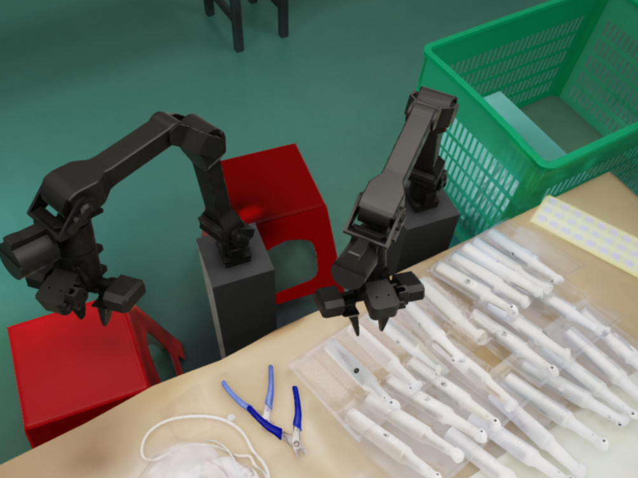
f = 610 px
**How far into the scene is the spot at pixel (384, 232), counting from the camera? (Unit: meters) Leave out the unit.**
1.00

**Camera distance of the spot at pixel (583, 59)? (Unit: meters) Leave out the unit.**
2.12

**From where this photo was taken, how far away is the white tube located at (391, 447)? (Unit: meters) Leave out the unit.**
1.04

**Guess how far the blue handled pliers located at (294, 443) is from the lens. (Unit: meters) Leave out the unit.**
1.08

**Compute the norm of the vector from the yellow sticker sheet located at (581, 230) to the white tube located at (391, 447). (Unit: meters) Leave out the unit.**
0.71

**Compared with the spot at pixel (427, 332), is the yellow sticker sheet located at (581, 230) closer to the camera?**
No.

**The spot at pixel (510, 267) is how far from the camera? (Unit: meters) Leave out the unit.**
1.26

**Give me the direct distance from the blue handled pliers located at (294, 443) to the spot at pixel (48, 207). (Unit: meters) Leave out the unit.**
1.71

